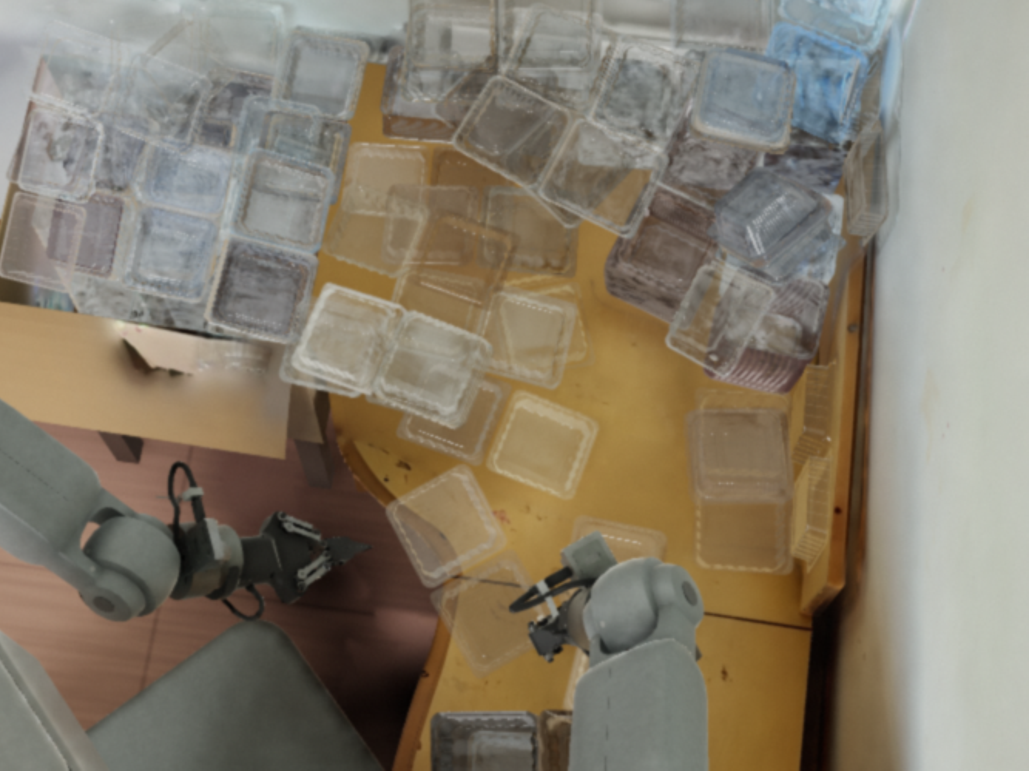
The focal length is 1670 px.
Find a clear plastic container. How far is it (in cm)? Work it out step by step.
Location: (434, 545)
Endpoints: (404, 549), (488, 503)
Span in pixels = √((488 − 404)² + (549 − 503)²) = 96 px
True span ≈ 10.4 cm
Distance = focal length × true span ÷ span in pixels = 1670 × 10.4 ÷ 96 = 180.9 cm
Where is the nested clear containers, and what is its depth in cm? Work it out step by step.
Location: (395, 336)
Endpoints: (308, 322), (481, 387)
Span in pixels = √((481 − 308)² + (387 − 322)²) = 185 px
True span ≈ 20.7 cm
Distance = focal length × true span ÷ span in pixels = 1670 × 20.7 ÷ 185 = 186.9 cm
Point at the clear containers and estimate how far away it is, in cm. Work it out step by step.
Location: (548, 141)
Endpoints: (468, 111), (652, 200)
Span in pixels = √((652 − 468)² + (200 − 111)²) = 204 px
True span ≈ 22.0 cm
Distance = focal length × true span ÷ span in pixels = 1670 × 22.0 ÷ 204 = 180.1 cm
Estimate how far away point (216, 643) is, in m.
2.28
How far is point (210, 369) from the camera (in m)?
1.96
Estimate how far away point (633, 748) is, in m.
1.29
